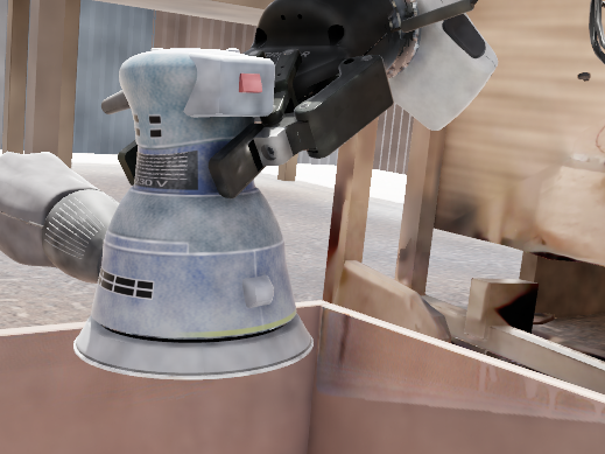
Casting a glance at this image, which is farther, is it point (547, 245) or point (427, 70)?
point (547, 245)

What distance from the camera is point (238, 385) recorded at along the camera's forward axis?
750 millimetres

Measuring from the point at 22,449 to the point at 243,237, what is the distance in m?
0.331

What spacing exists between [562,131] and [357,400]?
66.9 centimetres

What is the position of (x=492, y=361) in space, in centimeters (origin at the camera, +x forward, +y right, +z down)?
(65.1, 14.6, 10.3)

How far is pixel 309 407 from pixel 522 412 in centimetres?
24.5

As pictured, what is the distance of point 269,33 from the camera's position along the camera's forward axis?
0.496 metres

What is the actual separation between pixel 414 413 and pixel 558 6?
0.790 meters

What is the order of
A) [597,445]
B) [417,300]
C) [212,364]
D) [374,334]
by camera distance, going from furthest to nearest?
[417,300], [374,334], [597,445], [212,364]

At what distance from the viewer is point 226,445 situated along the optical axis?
0.752 metres

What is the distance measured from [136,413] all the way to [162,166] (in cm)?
34.2

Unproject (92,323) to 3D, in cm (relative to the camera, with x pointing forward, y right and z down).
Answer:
(42.4, -10.6, 4.9)

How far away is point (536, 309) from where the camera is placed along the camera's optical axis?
1785mm

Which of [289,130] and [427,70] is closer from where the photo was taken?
[289,130]

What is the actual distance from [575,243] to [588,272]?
67.9 cm

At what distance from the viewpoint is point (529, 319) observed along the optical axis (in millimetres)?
1359

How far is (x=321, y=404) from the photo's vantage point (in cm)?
79.9

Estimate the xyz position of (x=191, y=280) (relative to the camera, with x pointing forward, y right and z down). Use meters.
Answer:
(0.393, -0.052, 0.025)

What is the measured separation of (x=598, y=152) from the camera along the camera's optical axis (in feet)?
3.967

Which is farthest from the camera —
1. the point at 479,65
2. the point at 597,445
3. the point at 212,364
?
the point at 597,445

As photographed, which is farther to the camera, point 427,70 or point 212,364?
point 427,70

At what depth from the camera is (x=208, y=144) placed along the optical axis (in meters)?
0.404

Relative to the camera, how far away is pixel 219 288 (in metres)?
0.396
